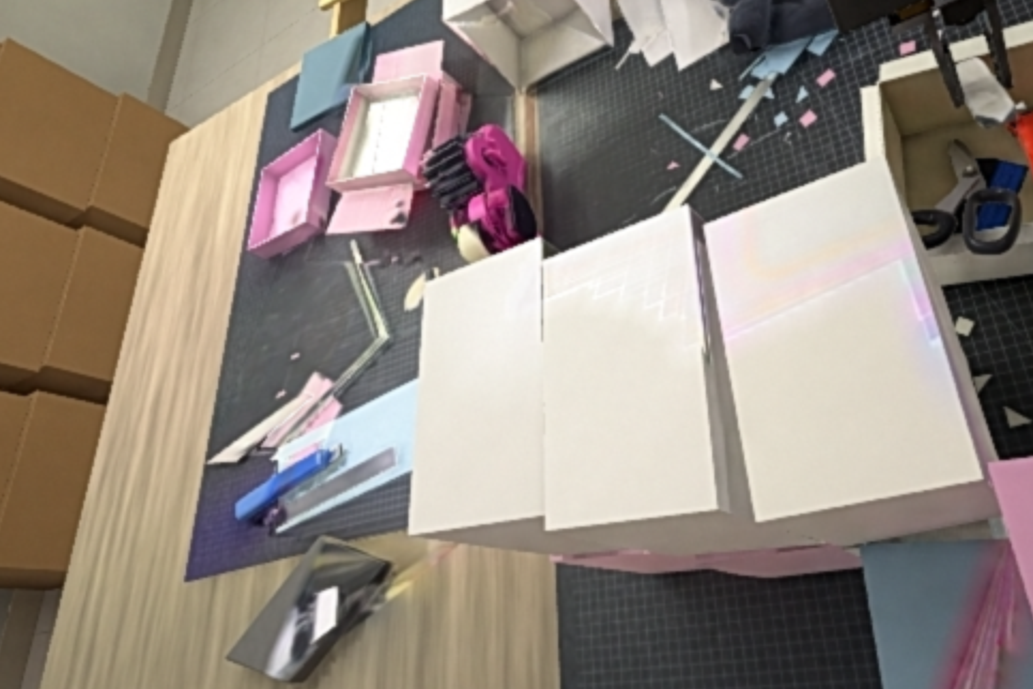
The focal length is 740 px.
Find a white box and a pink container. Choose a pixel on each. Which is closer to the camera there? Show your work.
White box: pixel (841, 386), depth ≈ 34.0 cm
Pink container: pixel (394, 159), depth ≈ 107.5 cm
Comparison: 34.0 < 107.5
Answer: white box
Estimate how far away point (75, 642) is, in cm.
113.9
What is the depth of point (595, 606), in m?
0.713
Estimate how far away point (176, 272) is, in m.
1.393
